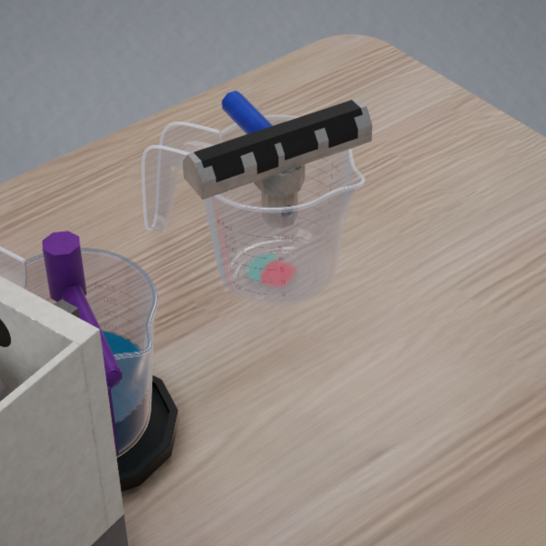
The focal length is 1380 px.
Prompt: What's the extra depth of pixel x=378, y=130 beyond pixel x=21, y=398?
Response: 429 mm

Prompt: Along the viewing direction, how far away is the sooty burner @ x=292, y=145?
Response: 787 mm

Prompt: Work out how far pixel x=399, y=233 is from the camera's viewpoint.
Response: 891 mm

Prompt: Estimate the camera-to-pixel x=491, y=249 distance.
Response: 878 mm

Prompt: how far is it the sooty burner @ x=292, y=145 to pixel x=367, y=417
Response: 160 mm

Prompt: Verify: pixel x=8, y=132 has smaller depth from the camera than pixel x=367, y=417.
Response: No

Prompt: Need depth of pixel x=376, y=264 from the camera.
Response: 868 mm

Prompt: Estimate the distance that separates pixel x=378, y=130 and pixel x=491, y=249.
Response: 147 mm

